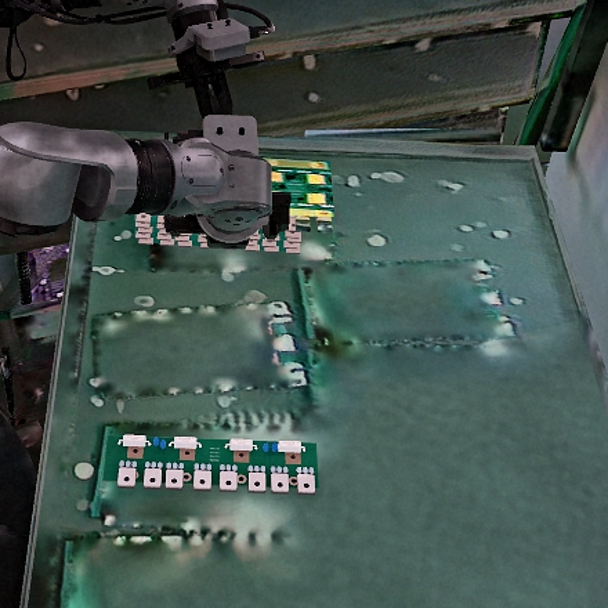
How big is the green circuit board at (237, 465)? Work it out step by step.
Real size ≈ 18.4 cm
Opposite edges: (103, 460), (317, 468)
Apparent size = sqrt((317 - 103)^2 + (468 - 460)^2) = 214 px
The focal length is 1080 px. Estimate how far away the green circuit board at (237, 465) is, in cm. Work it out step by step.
Depth = focal length * real size / apparent size = 1080 * 18.4 / 214 = 92.9 cm
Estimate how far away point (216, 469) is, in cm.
93.1
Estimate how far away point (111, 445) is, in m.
0.94
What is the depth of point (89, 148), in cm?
76.3
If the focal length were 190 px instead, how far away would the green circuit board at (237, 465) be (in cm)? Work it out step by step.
Depth = focal length * real size / apparent size = 190 * 18.4 / 214 = 16.3 cm
